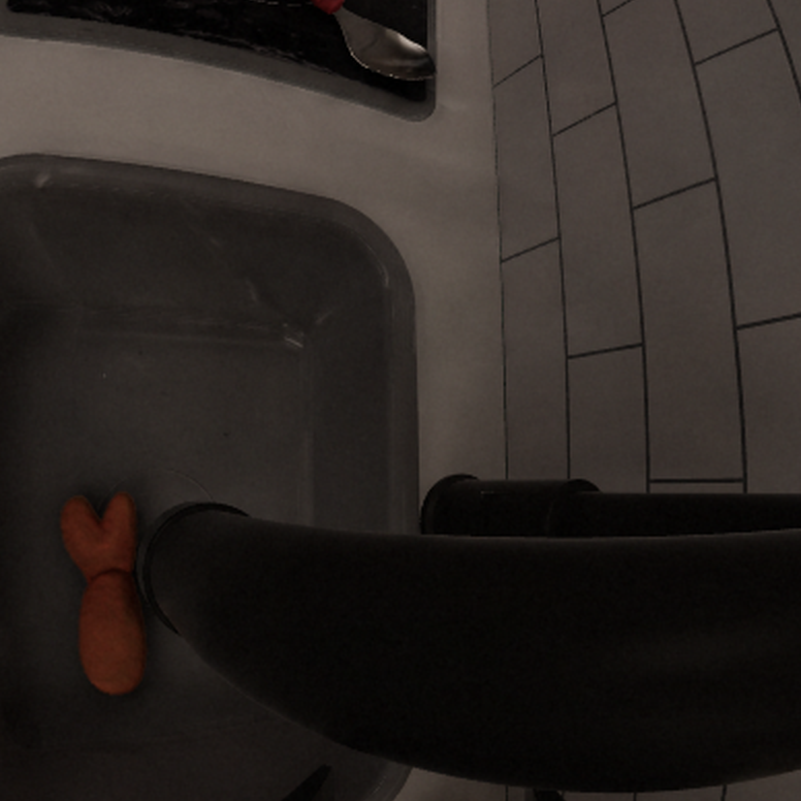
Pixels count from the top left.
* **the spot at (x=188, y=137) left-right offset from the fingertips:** Left: 9cm.
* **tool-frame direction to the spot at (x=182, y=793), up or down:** Down.
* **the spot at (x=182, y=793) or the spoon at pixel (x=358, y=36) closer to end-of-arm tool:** The spot at (x=182, y=793).
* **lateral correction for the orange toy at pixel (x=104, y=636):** Left: 12cm.
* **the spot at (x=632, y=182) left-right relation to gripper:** Right.
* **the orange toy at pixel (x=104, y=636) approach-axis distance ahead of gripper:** 6cm.
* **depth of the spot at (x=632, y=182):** 20cm.
